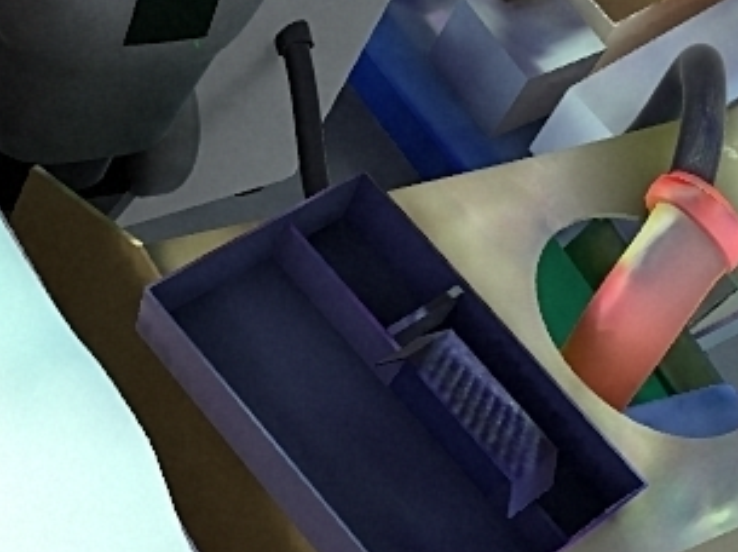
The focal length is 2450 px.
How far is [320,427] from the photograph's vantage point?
1.467 metres

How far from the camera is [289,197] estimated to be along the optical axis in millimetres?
3285

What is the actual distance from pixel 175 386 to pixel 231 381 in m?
0.071

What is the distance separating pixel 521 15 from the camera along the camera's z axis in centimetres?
317.1

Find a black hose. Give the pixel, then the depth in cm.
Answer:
(702, 78), 172.9 cm

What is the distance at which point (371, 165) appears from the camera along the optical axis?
336.7cm

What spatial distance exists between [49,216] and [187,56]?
1.052ft

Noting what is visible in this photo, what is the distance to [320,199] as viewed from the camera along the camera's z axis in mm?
1523

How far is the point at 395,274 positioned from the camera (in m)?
1.560

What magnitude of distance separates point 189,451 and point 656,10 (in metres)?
1.883

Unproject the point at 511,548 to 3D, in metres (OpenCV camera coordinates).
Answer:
(0.086, 0.163, 1.463)

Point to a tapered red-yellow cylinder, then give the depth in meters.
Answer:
[603, 354], 1.647 meters

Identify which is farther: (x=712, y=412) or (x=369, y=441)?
(x=712, y=412)

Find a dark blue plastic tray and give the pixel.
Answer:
[327, 289]

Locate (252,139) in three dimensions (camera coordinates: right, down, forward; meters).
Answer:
(-0.144, -0.169, 3.042)

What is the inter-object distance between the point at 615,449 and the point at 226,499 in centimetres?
24.1

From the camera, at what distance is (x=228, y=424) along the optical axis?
142.4cm

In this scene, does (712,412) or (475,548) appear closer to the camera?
(475,548)

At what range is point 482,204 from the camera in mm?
1635
